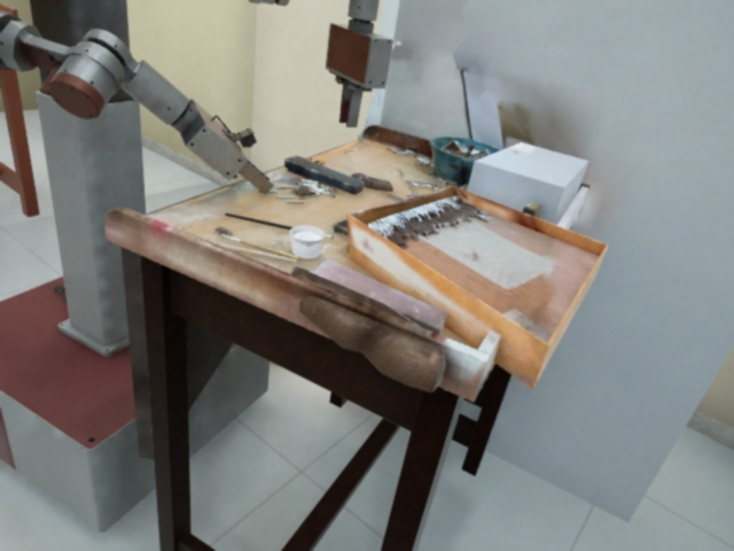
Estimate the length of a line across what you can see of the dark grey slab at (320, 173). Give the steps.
Real span ~ 17.1 cm
Endpoints: (284, 159), (363, 190)
Span in pixels = sqrt((363 - 284)**2 + (190 - 159)**2) = 85 px
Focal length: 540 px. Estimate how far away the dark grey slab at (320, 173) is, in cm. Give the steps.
Distance from the camera = focal length * real span / span in pixels = 540 * 17.1 / 85 = 108.6 cm
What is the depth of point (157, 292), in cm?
77.5
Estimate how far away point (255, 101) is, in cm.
271.5
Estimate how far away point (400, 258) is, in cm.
68.8
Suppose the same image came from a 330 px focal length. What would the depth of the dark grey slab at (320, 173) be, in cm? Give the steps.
Distance from the camera = focal length * real span / span in pixels = 330 * 17.1 / 85 = 66.4 cm
